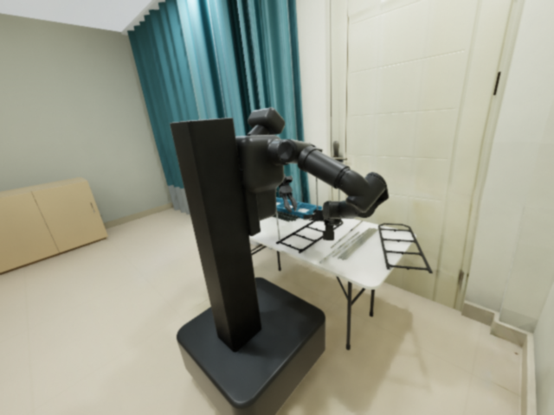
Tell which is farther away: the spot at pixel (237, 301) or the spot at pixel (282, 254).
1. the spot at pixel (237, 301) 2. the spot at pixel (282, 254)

2

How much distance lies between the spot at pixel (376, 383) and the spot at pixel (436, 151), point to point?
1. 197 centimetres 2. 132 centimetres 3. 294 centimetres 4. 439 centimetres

2

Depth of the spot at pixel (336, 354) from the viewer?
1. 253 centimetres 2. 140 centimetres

2

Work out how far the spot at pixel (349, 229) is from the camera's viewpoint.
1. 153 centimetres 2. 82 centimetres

1

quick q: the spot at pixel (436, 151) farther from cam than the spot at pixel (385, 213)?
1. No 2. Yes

1

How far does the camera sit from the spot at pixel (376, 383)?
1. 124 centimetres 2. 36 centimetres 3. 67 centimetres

1

